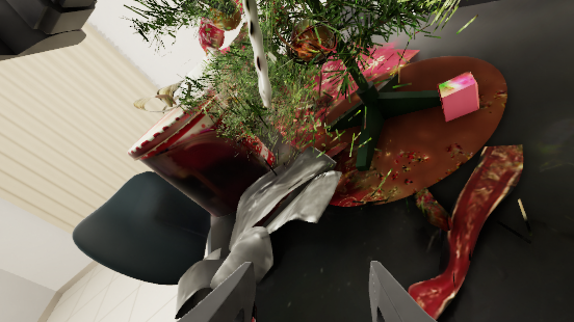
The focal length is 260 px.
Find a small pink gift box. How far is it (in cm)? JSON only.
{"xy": [462, 101], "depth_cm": 27.9}
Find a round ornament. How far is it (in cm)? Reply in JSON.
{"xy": [309, 48], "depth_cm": 17.0}
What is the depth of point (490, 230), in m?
0.196
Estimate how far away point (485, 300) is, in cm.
16.8
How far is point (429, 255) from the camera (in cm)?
20.8
